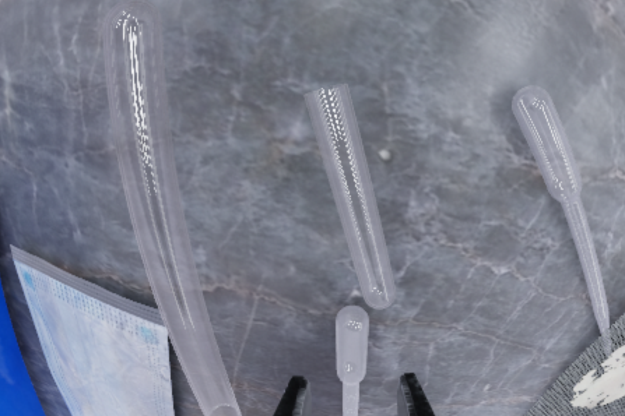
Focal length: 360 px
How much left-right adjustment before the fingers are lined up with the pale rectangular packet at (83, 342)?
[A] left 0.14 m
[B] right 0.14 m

[A]

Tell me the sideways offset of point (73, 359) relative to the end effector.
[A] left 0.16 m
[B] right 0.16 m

[A]

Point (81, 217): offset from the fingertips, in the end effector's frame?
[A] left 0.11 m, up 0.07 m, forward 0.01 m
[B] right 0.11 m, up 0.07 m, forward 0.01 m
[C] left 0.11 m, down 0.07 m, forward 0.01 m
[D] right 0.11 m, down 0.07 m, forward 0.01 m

[A]

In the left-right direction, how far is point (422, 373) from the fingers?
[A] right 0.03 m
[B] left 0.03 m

[A]

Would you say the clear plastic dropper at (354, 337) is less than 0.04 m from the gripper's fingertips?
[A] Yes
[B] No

[A]

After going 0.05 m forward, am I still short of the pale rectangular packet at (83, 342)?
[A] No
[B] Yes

[A]

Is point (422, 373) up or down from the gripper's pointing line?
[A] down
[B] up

[A]

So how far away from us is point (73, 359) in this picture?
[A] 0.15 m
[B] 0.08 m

[A]

